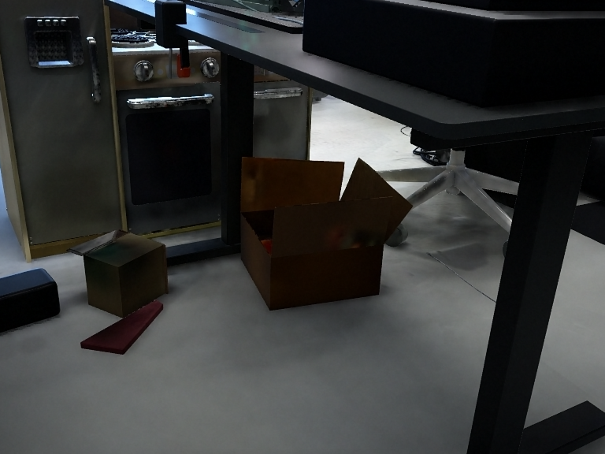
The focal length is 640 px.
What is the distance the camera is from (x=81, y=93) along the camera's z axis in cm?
170.4

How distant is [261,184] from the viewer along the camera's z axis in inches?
69.94

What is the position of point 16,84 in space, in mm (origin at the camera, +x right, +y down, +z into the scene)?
(-711, -354, 1620)

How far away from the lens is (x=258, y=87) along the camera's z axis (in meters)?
1.95

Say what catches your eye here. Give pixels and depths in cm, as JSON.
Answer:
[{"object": "dark box", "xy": [20, 304], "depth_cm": 147.6}, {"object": "black box", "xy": [455, 57], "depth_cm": 67.7}, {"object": "fridge door", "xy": [72, 203], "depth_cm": 180.0}, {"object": "chair", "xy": [436, 178], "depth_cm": 207.0}, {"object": "carton", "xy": [321, 237], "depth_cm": 156.0}]

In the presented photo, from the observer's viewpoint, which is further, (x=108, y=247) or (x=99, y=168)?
(x=99, y=168)

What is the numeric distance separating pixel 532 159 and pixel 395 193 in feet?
2.72

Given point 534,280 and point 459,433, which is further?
point 459,433

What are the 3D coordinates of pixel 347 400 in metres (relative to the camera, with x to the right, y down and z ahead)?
(0.092, 0.350, 1.297)

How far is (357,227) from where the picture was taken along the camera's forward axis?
62.12 inches

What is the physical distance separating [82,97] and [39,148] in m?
0.17

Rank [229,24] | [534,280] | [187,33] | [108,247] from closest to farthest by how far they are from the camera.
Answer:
1. [534,280]
2. [187,33]
3. [229,24]
4. [108,247]

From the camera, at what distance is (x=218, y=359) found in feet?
4.62

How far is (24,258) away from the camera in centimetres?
182.2

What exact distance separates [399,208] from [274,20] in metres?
0.64

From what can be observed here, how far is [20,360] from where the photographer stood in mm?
1385

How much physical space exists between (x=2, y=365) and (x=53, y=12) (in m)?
0.85

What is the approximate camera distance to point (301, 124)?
2.07 meters
